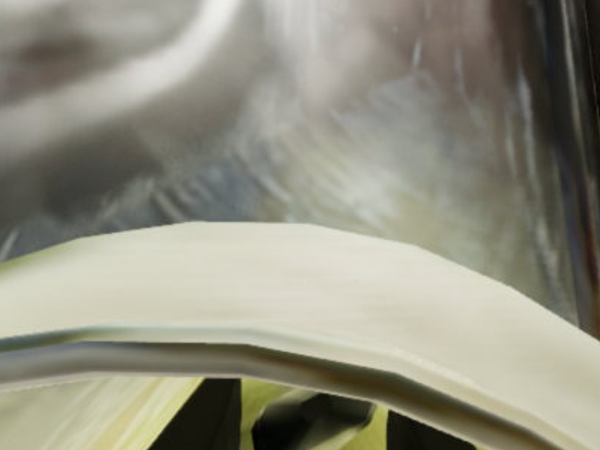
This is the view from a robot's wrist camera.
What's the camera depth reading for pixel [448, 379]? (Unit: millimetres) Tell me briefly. Close to 33 mm.
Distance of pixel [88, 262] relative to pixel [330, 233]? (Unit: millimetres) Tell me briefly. Close to 18 mm.
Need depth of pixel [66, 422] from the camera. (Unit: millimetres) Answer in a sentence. It's about 106 mm away.
